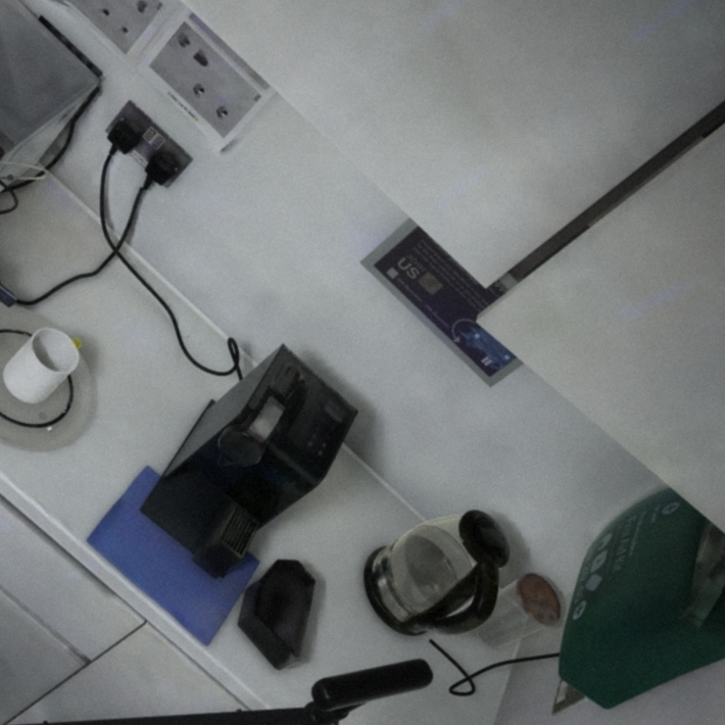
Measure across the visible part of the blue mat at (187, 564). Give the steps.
Actual size: about 25.1 cm
Opposite edges: (115, 503), (233, 604)
Apparent size = sqrt((233 - 115)^2 + (604 - 503)^2) = 155 px
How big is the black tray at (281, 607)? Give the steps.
Actual size: about 16.5 cm
Opposite edges: (265, 657), (285, 559)
Apparent size = sqrt((285 - 265)^2 + (657 - 559)^2) = 100 px
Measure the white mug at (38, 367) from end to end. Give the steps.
Actual size: about 12.4 cm
Opposite edges: (14, 396), (67, 335)
Apparent size = sqrt((67 - 14)^2 + (396 - 335)^2) = 81 px
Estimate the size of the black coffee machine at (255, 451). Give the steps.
Actual size: about 35.4 cm
Opposite edges: (173, 539), (323, 380)
Apparent size = sqrt((323 - 173)^2 + (539 - 380)^2) = 219 px
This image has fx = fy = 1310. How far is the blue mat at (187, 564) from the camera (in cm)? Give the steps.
Distance = focal length * actual size / apparent size = 1310 * 25.1 / 155 = 212.1 cm
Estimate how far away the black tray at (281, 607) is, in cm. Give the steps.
Distance = focal length * actual size / apparent size = 1310 * 16.5 / 100 = 216.2 cm
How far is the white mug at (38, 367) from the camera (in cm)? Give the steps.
Distance = focal length * actual size / apparent size = 1310 * 12.4 / 81 = 200.5 cm
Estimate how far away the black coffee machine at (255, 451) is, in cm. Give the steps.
Distance = focal length * actual size / apparent size = 1310 * 35.4 / 219 = 211.8 cm
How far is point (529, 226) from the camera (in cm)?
175.4
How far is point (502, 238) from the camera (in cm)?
177.9
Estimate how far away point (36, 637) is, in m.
2.185
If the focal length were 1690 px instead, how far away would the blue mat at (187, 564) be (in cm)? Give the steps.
Distance = focal length * actual size / apparent size = 1690 * 25.1 / 155 = 273.7 cm
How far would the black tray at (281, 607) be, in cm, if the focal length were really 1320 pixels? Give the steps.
Distance = focal length * actual size / apparent size = 1320 * 16.5 / 100 = 217.8 cm
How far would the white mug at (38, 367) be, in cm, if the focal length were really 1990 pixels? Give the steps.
Distance = focal length * actual size / apparent size = 1990 * 12.4 / 81 = 304.6 cm
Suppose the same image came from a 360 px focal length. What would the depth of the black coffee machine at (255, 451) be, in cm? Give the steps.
Distance = focal length * actual size / apparent size = 360 * 35.4 / 219 = 58.2 cm
